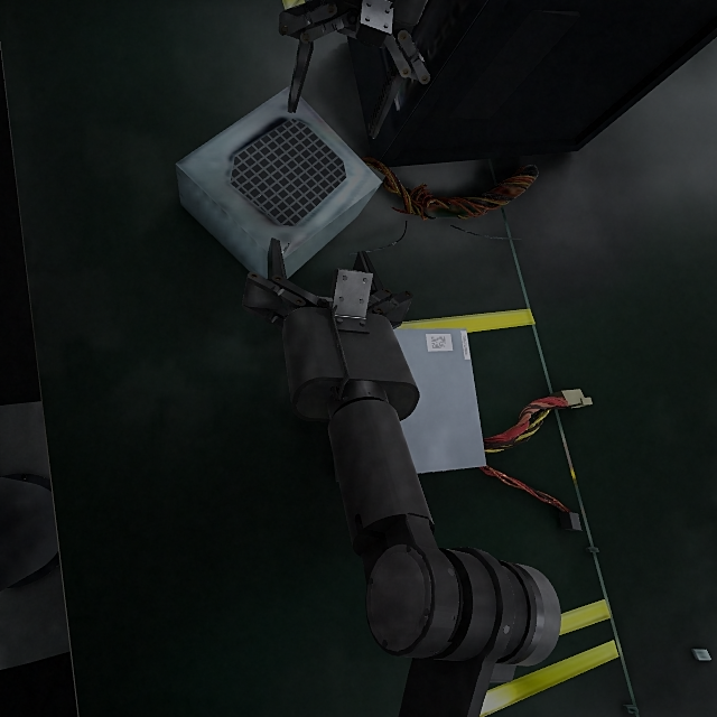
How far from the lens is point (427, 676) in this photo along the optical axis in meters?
0.328

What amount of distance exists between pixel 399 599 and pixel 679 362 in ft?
2.389

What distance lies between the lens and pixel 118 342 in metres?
0.608

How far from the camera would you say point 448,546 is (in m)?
0.677

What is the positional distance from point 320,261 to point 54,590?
900 mm

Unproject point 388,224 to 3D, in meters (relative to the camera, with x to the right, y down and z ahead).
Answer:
(0.038, -0.170, 0.749)

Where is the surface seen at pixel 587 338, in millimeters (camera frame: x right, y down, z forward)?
(317, -27, 814)

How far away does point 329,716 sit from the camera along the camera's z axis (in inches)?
23.34

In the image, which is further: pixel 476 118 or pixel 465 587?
pixel 476 118

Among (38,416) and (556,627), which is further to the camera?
(38,416)

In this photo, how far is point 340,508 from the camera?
645 millimetres

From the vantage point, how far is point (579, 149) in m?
0.874

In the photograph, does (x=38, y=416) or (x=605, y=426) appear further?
(x=38, y=416)

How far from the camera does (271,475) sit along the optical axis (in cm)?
62.9

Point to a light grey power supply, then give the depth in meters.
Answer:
(289, 174), 0.621 meters

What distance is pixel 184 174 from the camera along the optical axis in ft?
1.924

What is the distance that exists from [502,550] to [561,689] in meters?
0.169

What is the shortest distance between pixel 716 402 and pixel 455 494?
1.498ft
